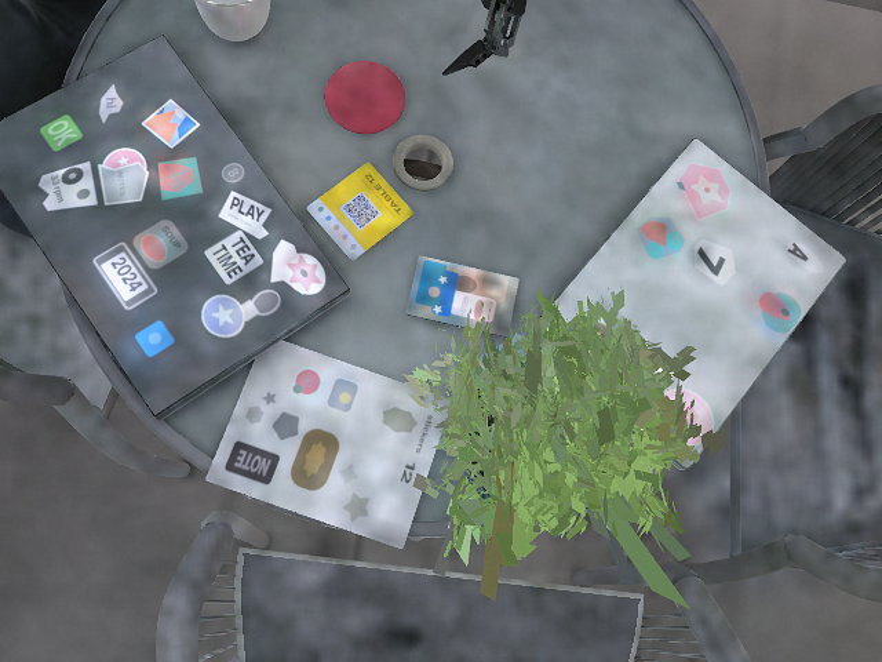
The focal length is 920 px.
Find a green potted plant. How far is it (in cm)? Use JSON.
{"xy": [561, 396], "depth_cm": 80.9}
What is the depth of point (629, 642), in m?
1.245
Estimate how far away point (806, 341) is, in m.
1.383
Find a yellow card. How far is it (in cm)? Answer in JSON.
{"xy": [361, 219], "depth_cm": 102.4}
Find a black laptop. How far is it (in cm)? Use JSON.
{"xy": [179, 235], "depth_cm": 97.1}
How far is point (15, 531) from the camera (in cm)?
160.3
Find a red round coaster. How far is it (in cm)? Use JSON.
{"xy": [352, 93], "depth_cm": 106.2}
